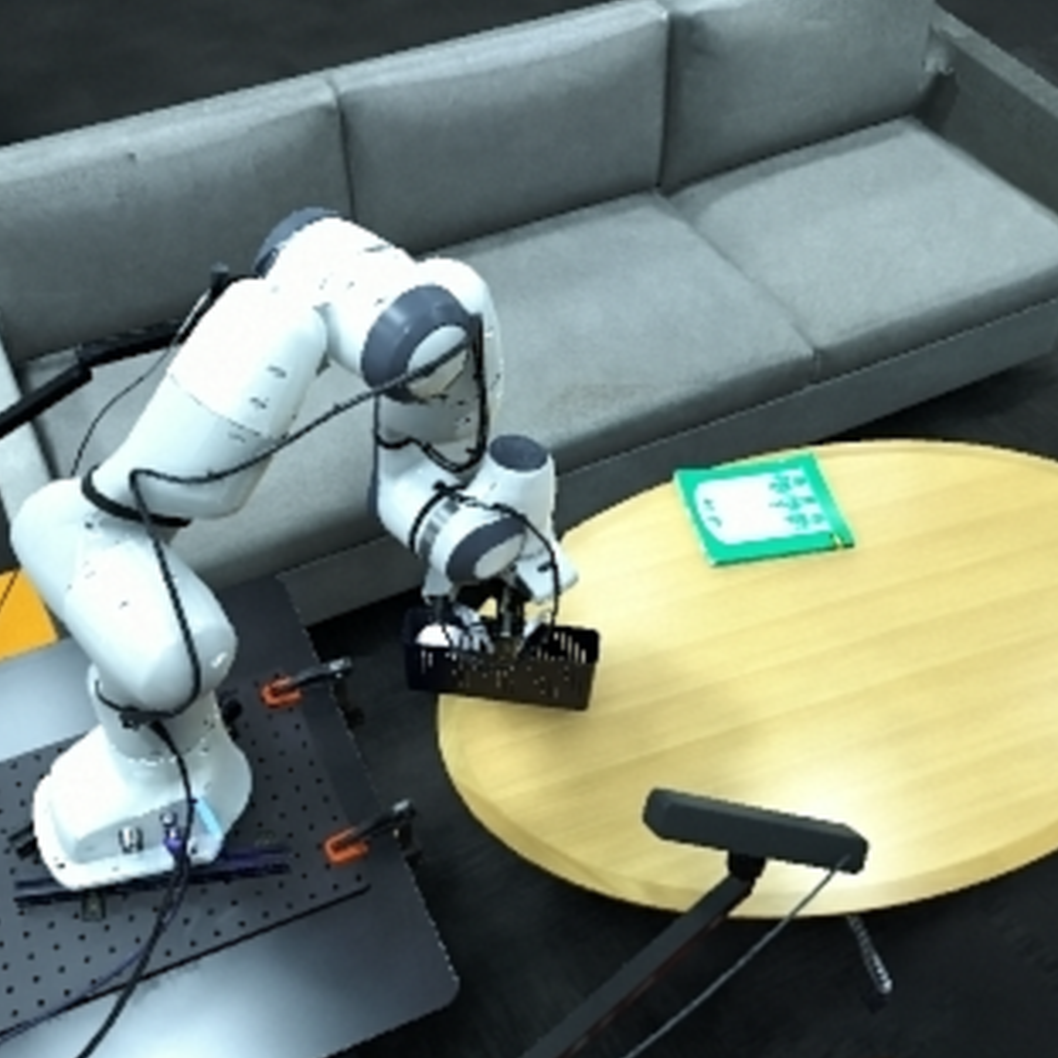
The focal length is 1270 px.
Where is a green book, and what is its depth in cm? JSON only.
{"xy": [787, 522], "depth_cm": 195.1}
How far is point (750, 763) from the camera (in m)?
1.68
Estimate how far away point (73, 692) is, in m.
1.50
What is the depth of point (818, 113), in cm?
282.4
